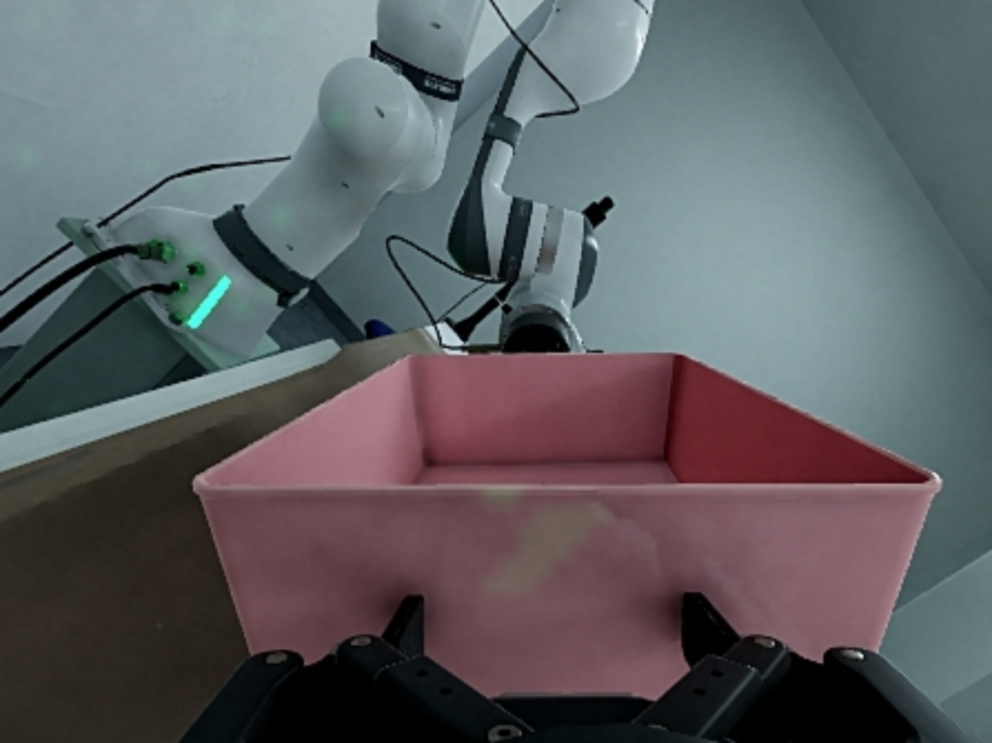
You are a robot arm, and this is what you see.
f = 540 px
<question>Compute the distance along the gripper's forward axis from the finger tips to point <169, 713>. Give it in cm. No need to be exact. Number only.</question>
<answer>4</answer>
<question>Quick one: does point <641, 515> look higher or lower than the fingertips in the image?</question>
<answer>higher</answer>
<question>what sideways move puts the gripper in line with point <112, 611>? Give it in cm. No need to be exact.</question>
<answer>left 19</answer>
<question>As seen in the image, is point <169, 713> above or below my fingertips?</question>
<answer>below</answer>
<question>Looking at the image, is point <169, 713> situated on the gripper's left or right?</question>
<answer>left</answer>
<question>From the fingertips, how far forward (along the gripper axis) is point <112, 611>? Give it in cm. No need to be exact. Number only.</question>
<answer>5</answer>
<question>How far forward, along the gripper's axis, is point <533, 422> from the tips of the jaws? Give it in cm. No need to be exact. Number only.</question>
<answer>29</answer>
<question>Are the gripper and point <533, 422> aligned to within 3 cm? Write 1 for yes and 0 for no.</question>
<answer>0</answer>
